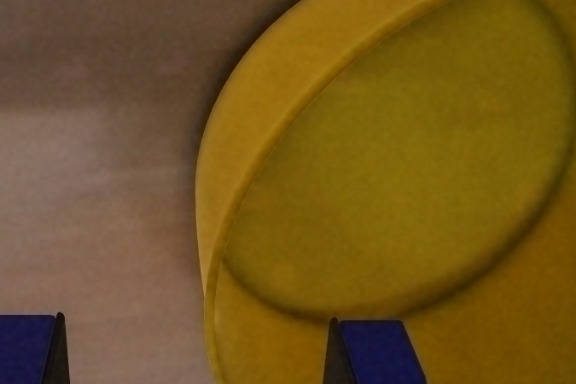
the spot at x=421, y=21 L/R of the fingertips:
right
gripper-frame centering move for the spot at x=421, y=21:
right 5.1 centimeters / up 4.2 centimeters
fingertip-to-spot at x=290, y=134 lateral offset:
right 2.3 centimeters
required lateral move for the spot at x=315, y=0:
right
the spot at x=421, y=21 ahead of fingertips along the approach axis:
6.3 centimeters
